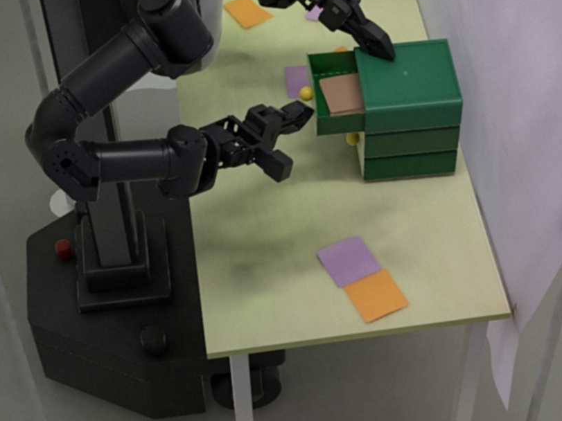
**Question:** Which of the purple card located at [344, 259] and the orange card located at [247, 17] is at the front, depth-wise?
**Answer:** the purple card

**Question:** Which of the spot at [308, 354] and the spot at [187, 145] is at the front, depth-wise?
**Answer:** the spot at [187, 145]

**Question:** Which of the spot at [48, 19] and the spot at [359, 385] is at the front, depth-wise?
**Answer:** the spot at [48, 19]

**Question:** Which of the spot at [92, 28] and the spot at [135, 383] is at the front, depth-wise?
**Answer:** the spot at [92, 28]

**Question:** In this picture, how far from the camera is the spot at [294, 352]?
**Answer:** approx. 3.39 metres

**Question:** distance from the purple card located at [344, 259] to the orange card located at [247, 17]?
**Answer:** approx. 0.74 metres

